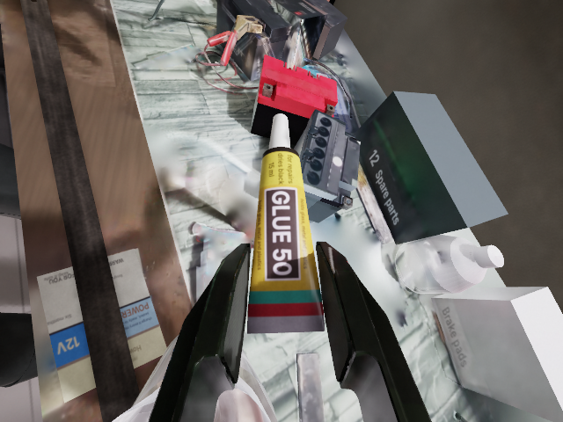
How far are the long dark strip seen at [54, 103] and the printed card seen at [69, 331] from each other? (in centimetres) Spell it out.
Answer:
Twenty-seven centimetres.
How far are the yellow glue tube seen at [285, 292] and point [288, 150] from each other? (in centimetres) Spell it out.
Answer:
Six centimetres.
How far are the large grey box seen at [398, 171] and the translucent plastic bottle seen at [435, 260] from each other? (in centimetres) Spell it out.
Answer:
Fourteen centimetres.
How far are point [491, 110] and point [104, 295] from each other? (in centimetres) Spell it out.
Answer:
One hundred twenty centimetres.
